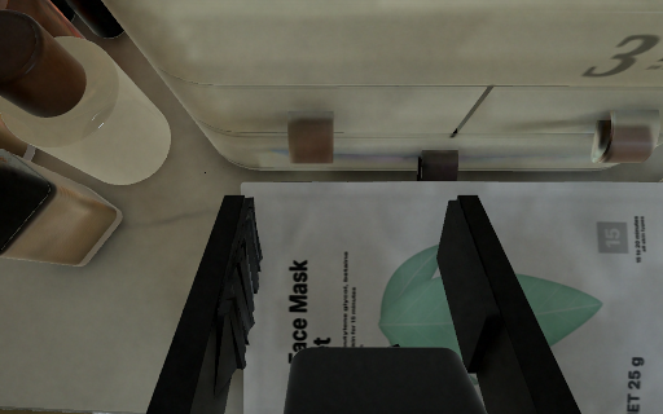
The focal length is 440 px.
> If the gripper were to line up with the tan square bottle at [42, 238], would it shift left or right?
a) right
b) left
b)
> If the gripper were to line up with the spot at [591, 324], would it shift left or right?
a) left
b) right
b)
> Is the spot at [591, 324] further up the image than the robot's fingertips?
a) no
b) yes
a)
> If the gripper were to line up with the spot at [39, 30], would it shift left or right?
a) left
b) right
a)
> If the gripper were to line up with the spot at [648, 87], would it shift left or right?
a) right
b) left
a)
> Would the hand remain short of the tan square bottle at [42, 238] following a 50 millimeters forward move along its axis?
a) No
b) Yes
a)
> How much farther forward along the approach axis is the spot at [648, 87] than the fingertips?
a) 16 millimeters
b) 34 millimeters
b)
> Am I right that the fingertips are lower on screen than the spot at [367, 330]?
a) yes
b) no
b)
